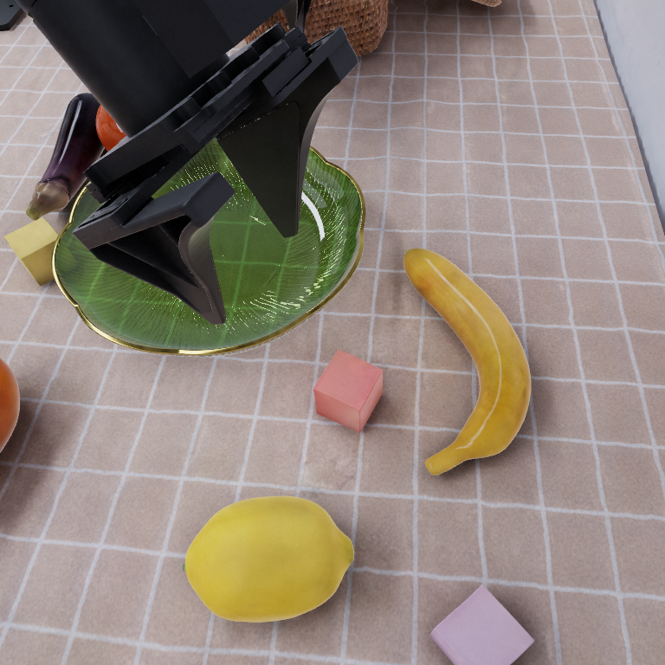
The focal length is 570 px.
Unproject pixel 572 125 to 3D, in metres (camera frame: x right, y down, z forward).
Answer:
(0.243, -0.209, 0.576)

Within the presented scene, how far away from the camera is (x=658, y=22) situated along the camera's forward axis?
1.834ft

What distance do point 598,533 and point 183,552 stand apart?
25.3 cm

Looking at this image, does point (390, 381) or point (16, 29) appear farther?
point (16, 29)

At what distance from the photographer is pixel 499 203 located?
1.689 ft

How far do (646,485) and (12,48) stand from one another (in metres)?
0.812

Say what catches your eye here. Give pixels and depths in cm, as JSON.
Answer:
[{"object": "yellow lemon", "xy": [258, 571], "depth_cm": 28.2}, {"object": "yellow banana", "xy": [502, 351], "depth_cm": 37.9}, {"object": "pink block", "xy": [355, 399], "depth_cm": 36.5}, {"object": "purple block", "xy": [484, 625], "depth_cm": 29.0}, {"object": "yellow block", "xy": [38, 239], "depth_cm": 45.9}]

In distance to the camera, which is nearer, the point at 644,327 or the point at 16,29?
the point at 644,327

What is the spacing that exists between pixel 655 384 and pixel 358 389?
0.215 meters

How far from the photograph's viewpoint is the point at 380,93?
0.620 m

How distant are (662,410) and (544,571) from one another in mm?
146

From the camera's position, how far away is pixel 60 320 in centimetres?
45.3

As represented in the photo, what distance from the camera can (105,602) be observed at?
33.2 centimetres

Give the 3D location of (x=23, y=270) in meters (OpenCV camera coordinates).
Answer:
(-0.263, -0.053, 0.486)

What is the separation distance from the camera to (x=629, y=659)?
1.011 ft

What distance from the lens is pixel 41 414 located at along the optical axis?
15.88 inches

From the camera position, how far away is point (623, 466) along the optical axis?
0.370 metres

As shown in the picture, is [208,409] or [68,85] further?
[68,85]
